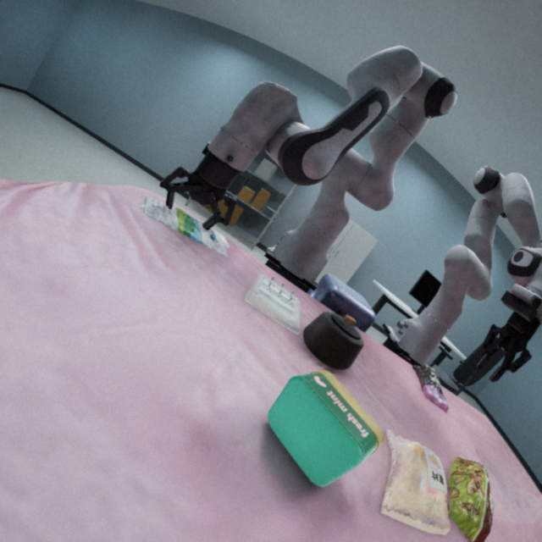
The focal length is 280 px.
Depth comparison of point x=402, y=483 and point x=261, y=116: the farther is point x=261, y=116.
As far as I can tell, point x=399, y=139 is 621mm from the camera.
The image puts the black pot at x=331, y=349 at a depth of 383mm.
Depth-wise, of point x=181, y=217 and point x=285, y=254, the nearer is point x=181, y=217.
